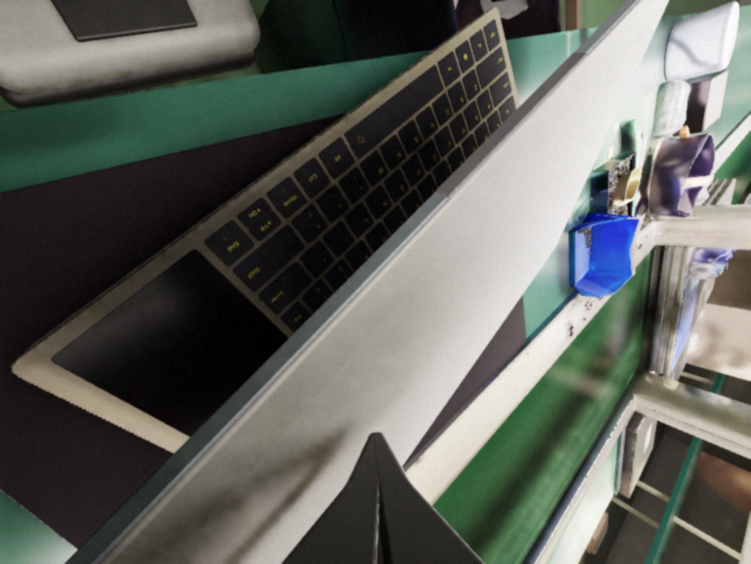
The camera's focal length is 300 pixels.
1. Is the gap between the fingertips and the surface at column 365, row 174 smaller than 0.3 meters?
yep
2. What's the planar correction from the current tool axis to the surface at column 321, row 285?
left by 0.033 meters, up by 0.036 meters
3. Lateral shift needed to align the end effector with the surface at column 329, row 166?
left by 0.026 meters
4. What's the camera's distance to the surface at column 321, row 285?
approximately 0.183 meters
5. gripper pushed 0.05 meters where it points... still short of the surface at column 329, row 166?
yep
